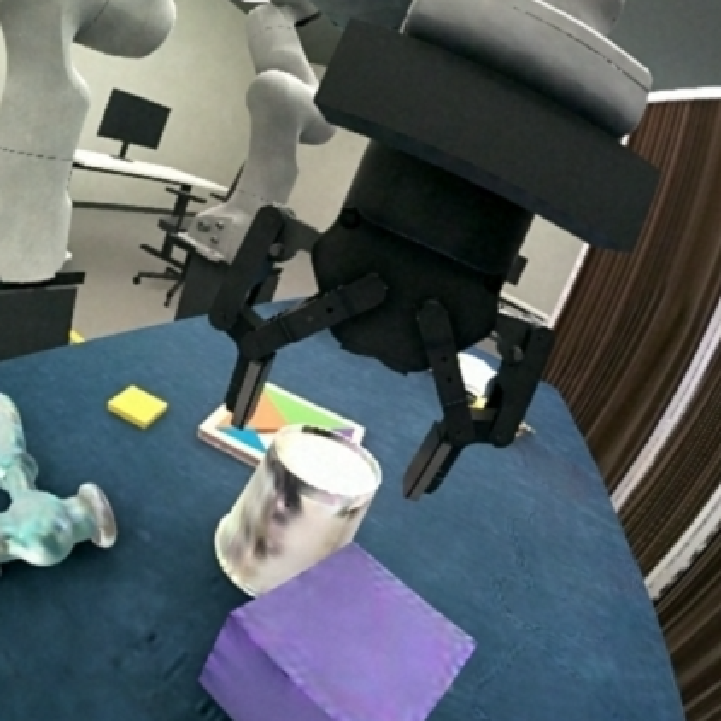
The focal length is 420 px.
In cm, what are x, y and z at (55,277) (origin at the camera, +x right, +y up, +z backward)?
(-36.3, 9.6, -40.6)

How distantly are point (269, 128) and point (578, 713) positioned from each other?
86.8 centimetres

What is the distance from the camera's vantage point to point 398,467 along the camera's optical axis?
385mm

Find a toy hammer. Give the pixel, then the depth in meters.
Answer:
(28, 516), 0.137 meters

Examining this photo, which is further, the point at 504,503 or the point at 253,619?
the point at 504,503

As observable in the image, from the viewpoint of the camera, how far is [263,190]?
74.4cm

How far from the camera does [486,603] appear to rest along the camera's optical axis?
256 millimetres

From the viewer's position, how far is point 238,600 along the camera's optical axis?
19.2 centimetres

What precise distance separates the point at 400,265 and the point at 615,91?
105 millimetres

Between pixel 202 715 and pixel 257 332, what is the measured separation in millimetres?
172

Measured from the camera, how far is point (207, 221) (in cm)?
78.7

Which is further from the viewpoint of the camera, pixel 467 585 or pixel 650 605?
pixel 650 605

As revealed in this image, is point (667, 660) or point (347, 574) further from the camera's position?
point (667, 660)

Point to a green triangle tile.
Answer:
(301, 416)

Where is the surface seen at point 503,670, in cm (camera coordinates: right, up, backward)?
(9.1, -19.1, -20.3)

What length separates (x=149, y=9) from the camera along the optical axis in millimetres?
315

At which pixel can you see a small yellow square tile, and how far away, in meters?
(137,404), 0.293 meters

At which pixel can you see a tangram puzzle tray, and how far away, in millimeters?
(246, 457), 300 millimeters

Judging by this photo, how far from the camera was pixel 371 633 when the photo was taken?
0.13 m

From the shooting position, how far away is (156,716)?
11.6cm

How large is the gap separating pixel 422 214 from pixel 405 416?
0.38 m

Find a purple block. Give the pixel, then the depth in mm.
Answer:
(315, 679), 108 mm
